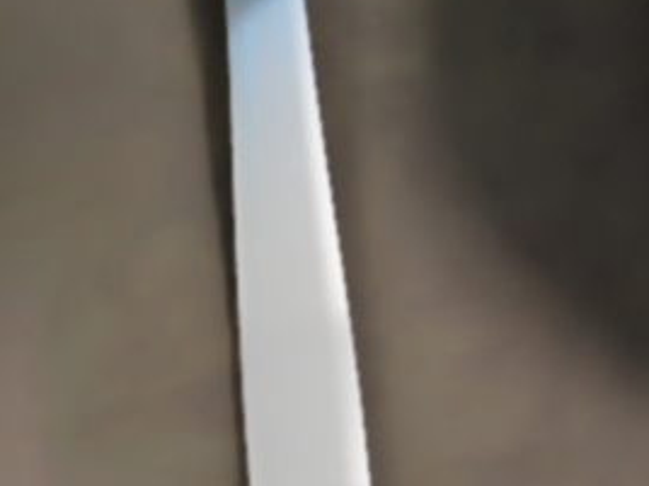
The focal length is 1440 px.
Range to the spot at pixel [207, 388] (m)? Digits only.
0.190
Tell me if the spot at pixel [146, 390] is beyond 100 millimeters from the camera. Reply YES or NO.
YES
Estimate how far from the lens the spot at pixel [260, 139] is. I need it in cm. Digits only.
19.8
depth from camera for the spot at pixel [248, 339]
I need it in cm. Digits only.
18.9
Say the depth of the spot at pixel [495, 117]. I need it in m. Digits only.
0.206
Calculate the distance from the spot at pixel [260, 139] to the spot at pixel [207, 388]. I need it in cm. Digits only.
3.5
